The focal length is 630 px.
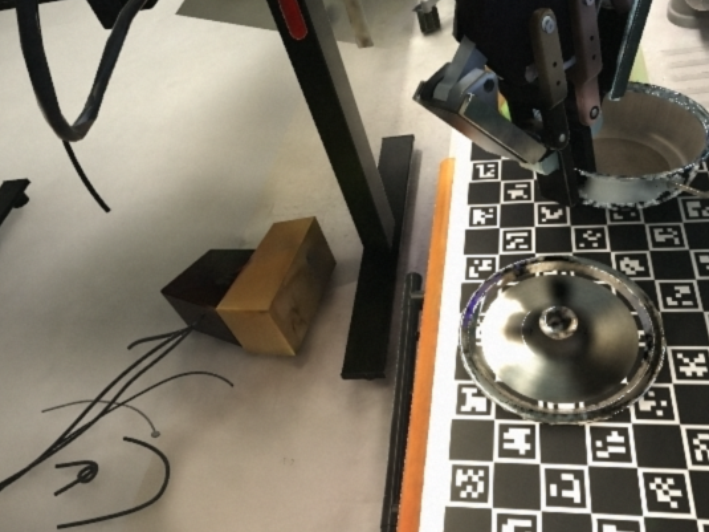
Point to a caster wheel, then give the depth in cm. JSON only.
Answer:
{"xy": [430, 19], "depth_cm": 168.6}

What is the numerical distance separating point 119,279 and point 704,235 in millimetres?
1269

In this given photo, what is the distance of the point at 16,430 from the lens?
1.195 metres

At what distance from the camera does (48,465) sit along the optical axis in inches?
44.28

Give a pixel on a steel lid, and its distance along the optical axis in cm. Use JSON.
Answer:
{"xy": [542, 356], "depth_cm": 29.7}

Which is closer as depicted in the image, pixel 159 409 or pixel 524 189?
pixel 524 189

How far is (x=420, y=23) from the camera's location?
1694 millimetres

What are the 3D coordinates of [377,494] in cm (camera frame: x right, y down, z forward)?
(3.4, 33.1, 92.2)

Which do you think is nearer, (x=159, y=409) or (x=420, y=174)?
(x=159, y=409)

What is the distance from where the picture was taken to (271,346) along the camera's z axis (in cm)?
112.1

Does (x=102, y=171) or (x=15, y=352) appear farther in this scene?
(x=102, y=171)

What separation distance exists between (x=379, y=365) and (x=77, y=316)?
69.4 cm

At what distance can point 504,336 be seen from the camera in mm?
311

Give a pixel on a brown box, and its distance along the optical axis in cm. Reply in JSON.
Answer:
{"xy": [284, 271], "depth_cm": 107.8}

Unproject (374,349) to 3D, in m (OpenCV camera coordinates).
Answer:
(0.034, 0.137, 1.038)

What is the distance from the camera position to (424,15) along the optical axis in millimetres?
1682

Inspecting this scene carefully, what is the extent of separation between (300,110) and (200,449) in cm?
91.4

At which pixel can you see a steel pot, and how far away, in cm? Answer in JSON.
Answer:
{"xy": [655, 147], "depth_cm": 36.0}

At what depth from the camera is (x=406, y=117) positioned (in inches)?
59.05

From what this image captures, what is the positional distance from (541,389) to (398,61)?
1.508m

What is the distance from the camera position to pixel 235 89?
1.795 metres
